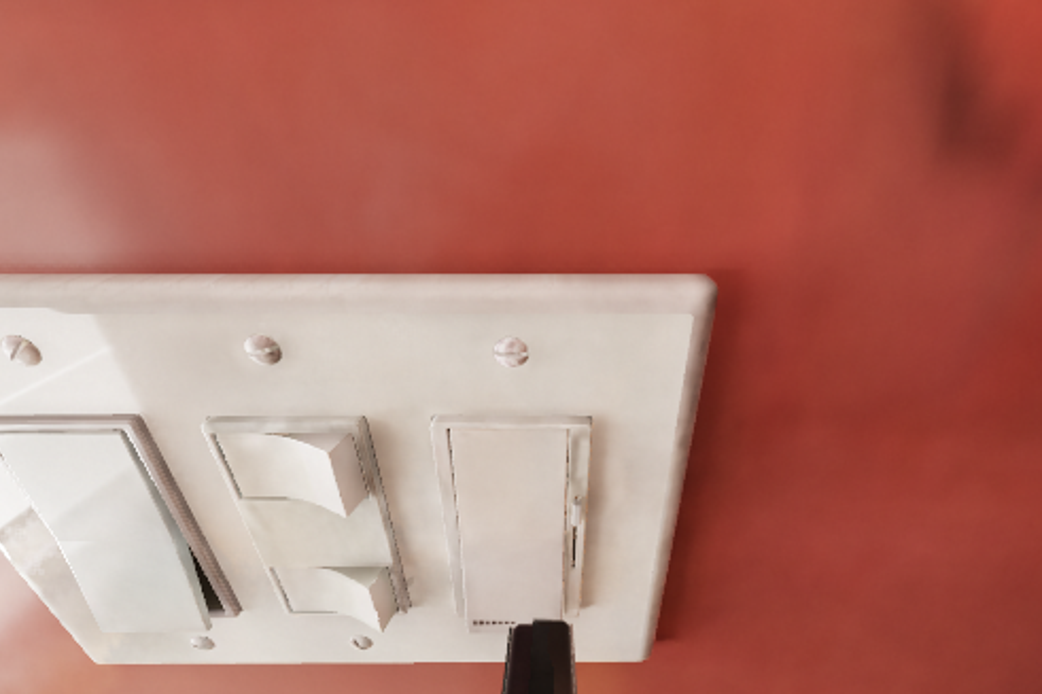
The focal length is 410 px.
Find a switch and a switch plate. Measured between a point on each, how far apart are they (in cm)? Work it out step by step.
Switch: pixel (300, 467), depth ≈ 8.6 cm
Switch plate: pixel (192, 387), depth ≈ 8.2 cm
Gap in the image plane ≈ 2.6 cm
Depth gap = 8.6 − 8.2 = 0.4 cm
Straight-line distance = √(gap in the image plane² + depth gap²) = √(2.6² + 0.4²) = 2.6 cm
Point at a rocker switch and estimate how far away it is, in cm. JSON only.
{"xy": [141, 531], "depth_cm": 9.4}
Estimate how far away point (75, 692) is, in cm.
14.4
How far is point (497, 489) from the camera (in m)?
0.089
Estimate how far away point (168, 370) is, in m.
0.080
